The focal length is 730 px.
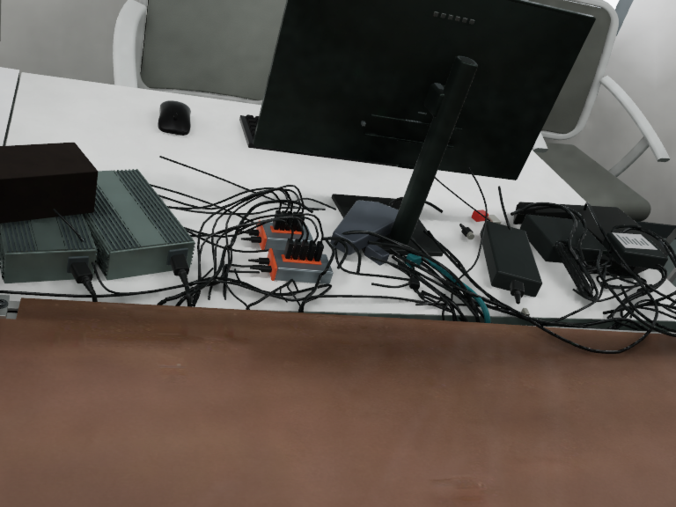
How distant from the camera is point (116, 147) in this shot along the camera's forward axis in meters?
1.31

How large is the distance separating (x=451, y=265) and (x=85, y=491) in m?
0.74

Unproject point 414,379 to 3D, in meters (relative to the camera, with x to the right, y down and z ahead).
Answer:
(0.100, 0.167, 0.967)

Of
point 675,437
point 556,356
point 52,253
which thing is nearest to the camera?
point 52,253

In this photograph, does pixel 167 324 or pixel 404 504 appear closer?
pixel 404 504

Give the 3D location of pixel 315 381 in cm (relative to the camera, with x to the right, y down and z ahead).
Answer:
(-2.8, 16.0, 91.4)

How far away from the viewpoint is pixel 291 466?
79.1cm

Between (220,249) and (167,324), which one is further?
(220,249)

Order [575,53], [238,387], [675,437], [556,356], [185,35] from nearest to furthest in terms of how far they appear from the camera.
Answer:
[238,387], [675,437], [556,356], [575,53], [185,35]

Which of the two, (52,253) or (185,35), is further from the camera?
(185,35)

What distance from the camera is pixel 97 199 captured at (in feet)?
3.46

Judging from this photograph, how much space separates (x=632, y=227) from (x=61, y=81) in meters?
1.18

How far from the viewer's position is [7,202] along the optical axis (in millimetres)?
934

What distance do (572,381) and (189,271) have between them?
573 millimetres

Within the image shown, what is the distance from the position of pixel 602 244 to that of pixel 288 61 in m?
0.72

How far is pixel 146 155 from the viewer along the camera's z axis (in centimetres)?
131.0

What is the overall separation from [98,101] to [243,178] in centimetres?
35.8

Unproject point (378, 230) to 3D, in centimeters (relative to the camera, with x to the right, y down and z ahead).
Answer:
(6.7, -3.9, 122.5)

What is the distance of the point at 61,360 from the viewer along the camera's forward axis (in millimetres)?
833

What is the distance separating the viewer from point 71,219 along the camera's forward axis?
996 mm

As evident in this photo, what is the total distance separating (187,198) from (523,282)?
57.8cm

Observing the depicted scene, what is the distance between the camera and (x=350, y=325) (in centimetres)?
103.1

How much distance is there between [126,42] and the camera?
6.186 ft
